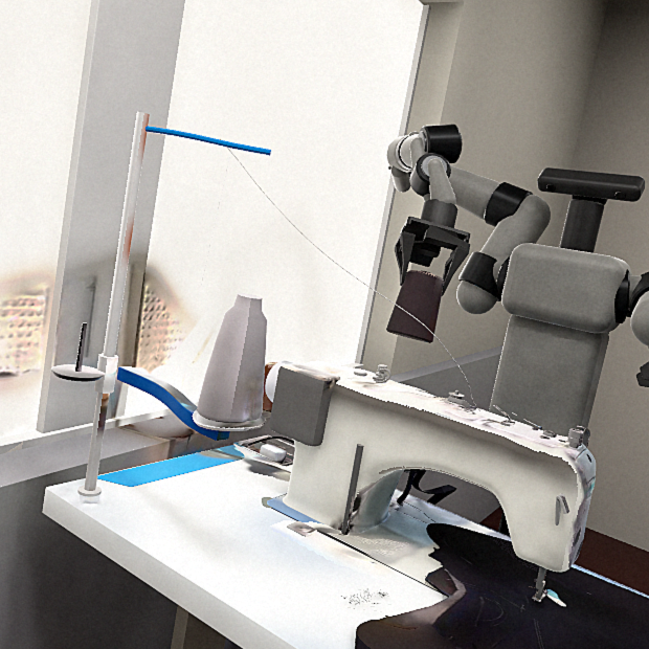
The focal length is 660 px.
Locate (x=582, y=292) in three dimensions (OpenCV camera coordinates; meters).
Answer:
(0.440, -0.054, 1.132)

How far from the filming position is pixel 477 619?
81.1 centimetres

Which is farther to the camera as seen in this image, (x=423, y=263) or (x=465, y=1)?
(x=465, y=1)

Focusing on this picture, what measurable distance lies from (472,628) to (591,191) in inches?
29.93

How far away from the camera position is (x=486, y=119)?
2.259 metres

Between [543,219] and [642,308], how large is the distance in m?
0.305

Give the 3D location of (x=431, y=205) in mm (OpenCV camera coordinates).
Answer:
(170, -189, 1054)

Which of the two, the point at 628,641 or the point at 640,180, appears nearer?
the point at 628,641

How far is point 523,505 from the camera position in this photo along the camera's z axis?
0.842 meters

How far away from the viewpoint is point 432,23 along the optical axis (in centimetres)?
195.9

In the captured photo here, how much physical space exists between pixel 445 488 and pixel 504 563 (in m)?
0.217

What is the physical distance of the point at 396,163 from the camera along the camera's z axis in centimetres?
128.7

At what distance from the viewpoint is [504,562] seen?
0.981 metres

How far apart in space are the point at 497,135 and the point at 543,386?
1.446 meters

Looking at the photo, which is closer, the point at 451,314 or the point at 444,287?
the point at 444,287

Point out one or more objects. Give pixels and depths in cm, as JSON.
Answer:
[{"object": "black thread cone", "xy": [423, 291], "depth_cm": 100.5}]

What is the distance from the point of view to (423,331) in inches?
39.46

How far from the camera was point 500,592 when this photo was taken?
34.87 inches
